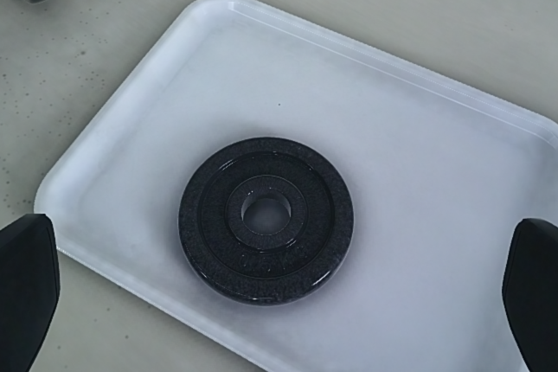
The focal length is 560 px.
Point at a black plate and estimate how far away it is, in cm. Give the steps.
Location: (205, 216)
Edges: (204, 282), (327, 159)
Size in pixels = sqrt((327 - 204)^2 + (282 - 159)^2) = 174 px
True size: about 9.1 cm
Distance from the camera = focal length * true size / size in pixels = 560 * 9.1 / 174 = 29.3 cm
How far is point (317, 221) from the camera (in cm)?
29.4
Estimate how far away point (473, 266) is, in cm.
29.5
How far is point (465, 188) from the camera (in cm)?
31.8
